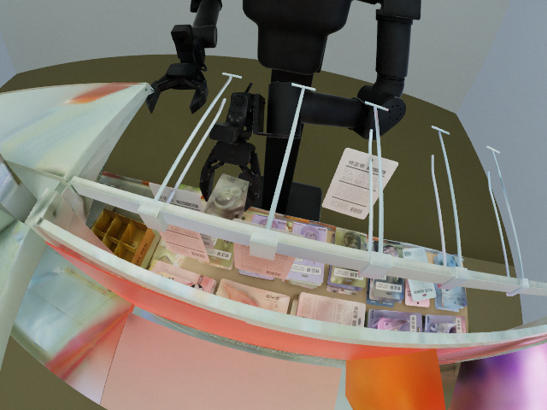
[request] How much distance lies between the peg hook @ column 446, row 285 and the display rack hardware @ column 526, row 287, point to point? Round it. Tell me briefly.
[reply] Approximately 6 inches.
[request] Say the depth of the display rack hardware @ column 526, row 287. Round it. Tell me briefly.
[reply] About 9 inches from the camera.
[request] Which sits in front relative to the camera, the surface at column 355, row 115 or the peg hook @ column 446, row 285? Tell me briefly.
[reply] Pretty sure it's the peg hook @ column 446, row 285.
[request] Distance of the surface at column 19, row 194 from the lens? Round it. Tell me briefly.
[reply] Estimated at 9 inches.
[request] Compute the norm of the vector from the surface at column 312, row 71 to the surface at column 201, row 43. Round it. Tell me briefly.
[reply] Approximately 13 inches.
[request] Between the surface at column 287, row 134 and the surface at column 201, row 43, how much farther out is the latter? Round it. Tell me briefly.
[reply] Approximately 3 inches.
[request] Let me check the distance from the surface at column 19, row 194 to the surface at column 139, row 248. Round it. Tell me briefly.
[reply] Around 14 inches, point to point.
